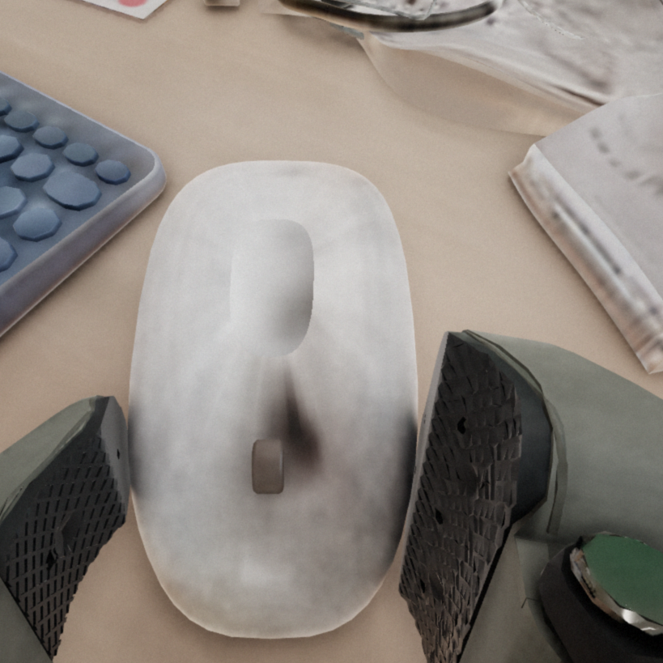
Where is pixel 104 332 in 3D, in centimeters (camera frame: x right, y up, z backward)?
(-8.0, -0.1, -12.9)

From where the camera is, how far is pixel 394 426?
74 millimetres

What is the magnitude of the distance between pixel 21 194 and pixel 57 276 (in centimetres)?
3.4

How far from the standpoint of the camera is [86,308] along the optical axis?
0.133m

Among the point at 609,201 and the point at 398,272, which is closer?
the point at 398,272

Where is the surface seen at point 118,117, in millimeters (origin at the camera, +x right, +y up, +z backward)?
(-101, 99, -182)

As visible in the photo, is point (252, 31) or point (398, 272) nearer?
point (398, 272)

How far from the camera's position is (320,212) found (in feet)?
0.295

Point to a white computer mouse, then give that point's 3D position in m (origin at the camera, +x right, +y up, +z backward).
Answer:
[246, 481], at (-0.016, -0.028, -0.067)

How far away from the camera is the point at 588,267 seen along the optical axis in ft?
0.491

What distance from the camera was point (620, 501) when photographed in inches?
1.35

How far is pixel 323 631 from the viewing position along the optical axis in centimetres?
7.3

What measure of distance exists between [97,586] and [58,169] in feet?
0.488

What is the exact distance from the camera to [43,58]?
0.656ft

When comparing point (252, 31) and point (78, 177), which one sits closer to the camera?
point (78, 177)

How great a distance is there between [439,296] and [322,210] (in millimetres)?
70

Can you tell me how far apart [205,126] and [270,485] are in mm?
175

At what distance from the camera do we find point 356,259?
0.274 ft
